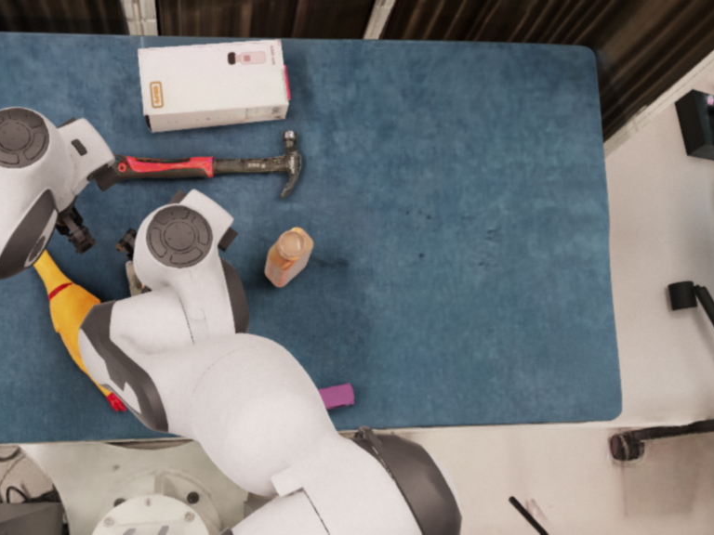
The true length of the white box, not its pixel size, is 0.21 meters.
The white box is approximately 0.12 meters in width.
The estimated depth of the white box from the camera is 1.44 meters.
